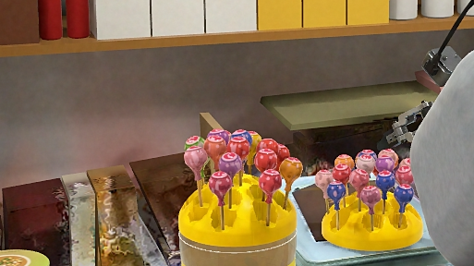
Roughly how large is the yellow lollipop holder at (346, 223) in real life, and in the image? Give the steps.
Real size ≈ 13.9 cm
Edges: (362, 150), (375, 251)
Size in pixels = √((375 - 362)² + (251 - 150)²) = 102 px
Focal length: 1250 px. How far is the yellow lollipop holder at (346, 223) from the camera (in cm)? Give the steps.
Depth = focal length · real size / size in pixels = 1250 · 13.9 / 102 = 170.3 cm
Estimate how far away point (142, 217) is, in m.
2.73
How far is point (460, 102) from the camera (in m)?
0.75
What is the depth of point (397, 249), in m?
1.65
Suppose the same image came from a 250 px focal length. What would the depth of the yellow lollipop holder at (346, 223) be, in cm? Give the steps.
Depth = focal length · real size / size in pixels = 250 · 13.9 / 102 = 34.1 cm
